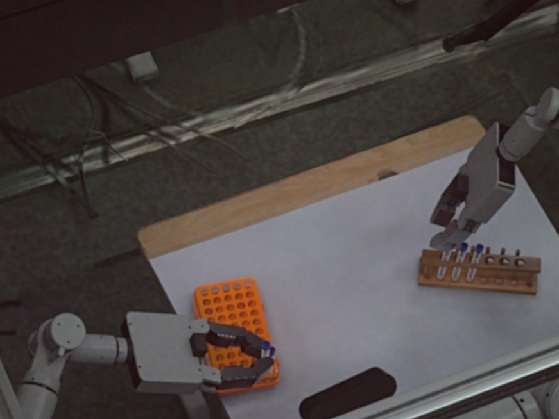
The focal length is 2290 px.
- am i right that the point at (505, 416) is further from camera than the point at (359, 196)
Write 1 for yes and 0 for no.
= 0
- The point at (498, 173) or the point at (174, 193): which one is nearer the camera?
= point at (498, 173)
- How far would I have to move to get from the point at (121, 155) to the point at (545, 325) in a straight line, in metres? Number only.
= 1.35
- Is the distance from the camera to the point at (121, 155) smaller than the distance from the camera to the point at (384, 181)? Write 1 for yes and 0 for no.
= 0
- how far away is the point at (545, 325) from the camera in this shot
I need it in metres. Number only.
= 4.55
